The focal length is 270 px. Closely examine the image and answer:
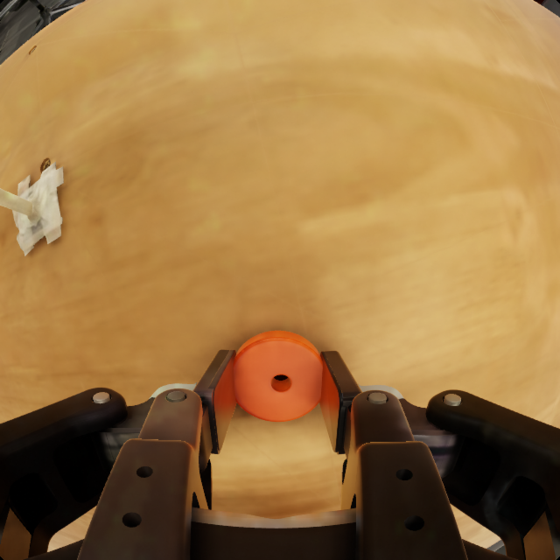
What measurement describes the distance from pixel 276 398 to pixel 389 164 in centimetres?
10.4

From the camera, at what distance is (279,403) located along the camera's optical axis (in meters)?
0.096

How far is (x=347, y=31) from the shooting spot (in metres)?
0.092

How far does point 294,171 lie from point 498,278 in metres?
0.110

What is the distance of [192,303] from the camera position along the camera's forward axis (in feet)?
0.342

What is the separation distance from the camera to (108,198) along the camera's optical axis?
10.0 cm

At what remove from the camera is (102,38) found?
91 millimetres

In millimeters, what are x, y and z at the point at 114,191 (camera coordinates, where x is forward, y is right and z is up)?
(100, -73, 39)

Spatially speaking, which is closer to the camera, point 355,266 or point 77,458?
point 77,458

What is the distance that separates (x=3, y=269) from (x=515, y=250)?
288 millimetres

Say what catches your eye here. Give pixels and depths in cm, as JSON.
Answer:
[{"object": "white post", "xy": [46, 221], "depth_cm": 9.8}, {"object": "orange disc", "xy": [299, 359], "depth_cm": 9.4}]

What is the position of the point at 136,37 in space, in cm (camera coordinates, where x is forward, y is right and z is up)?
(9.1, -8.0, 13.4)

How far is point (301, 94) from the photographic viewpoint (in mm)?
96

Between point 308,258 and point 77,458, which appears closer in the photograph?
point 77,458

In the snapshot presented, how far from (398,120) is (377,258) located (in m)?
0.063

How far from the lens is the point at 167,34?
3.62 inches

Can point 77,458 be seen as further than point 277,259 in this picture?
No

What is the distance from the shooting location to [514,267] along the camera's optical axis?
10.3 cm
